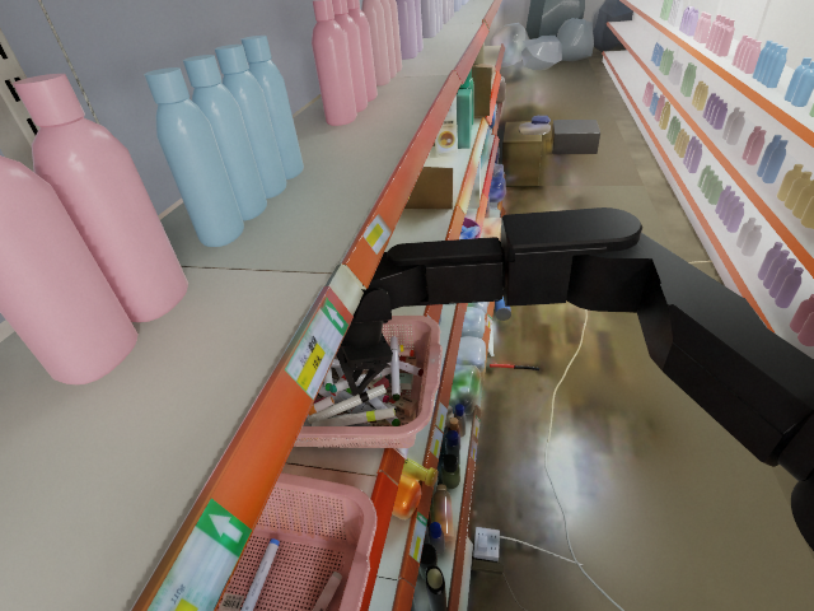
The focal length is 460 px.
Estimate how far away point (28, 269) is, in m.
0.32
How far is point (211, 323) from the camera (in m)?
0.43
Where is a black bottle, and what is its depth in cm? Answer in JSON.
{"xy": [438, 596], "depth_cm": 121.0}
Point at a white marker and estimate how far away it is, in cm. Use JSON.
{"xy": [330, 413], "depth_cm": 73.1}
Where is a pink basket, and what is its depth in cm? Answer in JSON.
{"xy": [355, 508], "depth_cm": 58.7}
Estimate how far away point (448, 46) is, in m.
1.50
